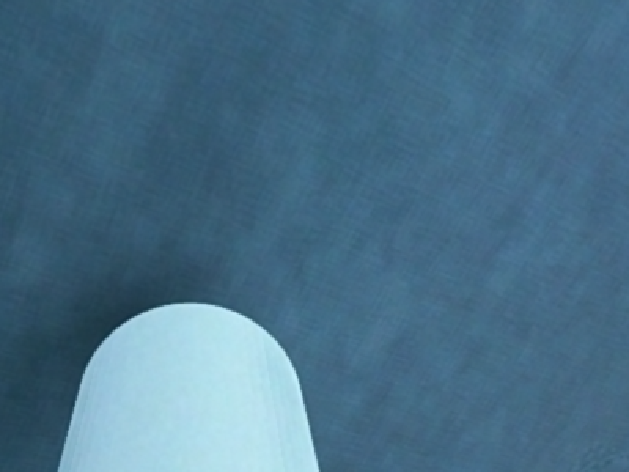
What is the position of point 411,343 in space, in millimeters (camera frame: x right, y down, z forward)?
(45, 55, 349)

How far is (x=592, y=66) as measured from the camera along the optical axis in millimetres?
328

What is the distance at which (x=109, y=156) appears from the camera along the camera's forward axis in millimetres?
259

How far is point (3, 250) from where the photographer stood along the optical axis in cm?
25.5

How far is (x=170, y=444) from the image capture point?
0.427ft

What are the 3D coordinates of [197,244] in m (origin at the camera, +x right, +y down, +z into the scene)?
(-0.053, 0.004, 0.287)

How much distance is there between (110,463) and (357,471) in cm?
26.1

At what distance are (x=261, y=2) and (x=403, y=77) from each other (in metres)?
0.07

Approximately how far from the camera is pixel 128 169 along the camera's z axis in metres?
0.26

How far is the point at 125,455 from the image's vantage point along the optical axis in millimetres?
129

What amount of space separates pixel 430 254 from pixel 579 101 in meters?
0.10

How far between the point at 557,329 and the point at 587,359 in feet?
0.10

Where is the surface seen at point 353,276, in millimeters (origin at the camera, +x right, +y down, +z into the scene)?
(15, 19, 322)

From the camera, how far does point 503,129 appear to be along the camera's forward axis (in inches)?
12.71

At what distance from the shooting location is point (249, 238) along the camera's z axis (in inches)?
11.61

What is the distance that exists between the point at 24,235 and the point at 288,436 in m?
0.16

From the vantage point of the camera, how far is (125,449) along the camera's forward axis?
0.431 ft
